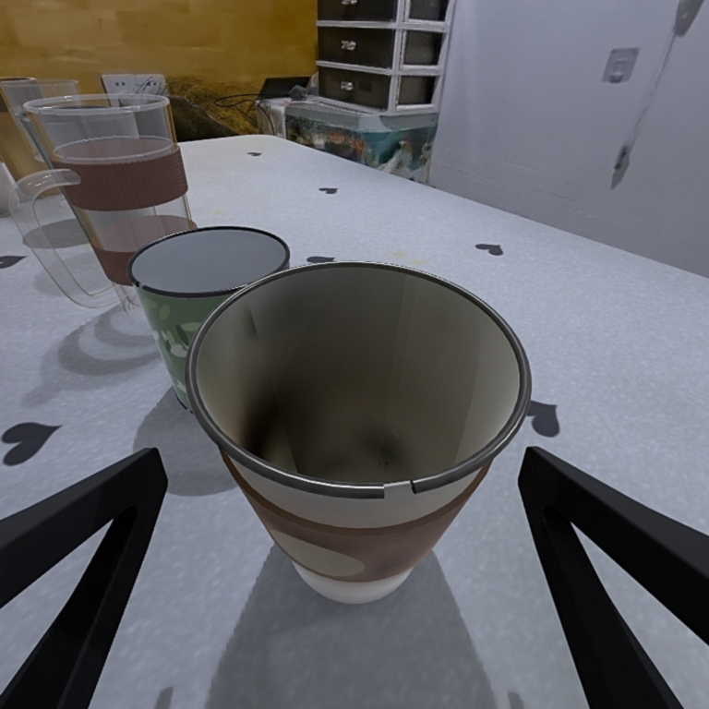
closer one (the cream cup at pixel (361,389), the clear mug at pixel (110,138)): The cream cup.
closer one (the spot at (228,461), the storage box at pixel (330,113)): The spot at (228,461).
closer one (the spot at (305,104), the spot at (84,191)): The spot at (84,191).
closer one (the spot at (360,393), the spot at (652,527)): The spot at (652,527).
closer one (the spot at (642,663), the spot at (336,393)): The spot at (642,663).
